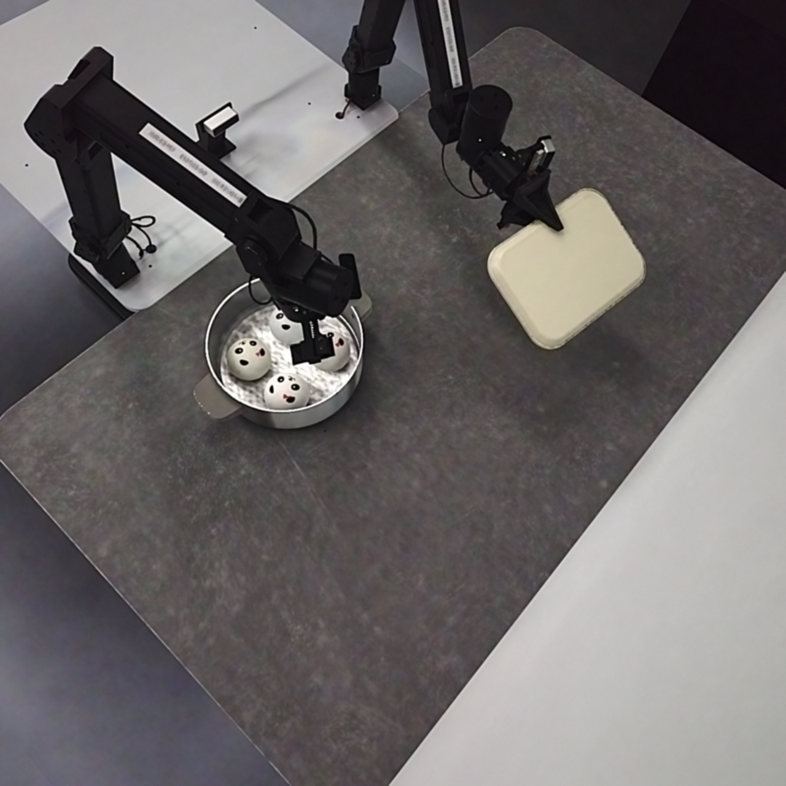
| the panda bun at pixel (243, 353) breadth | 0.069 meters. |
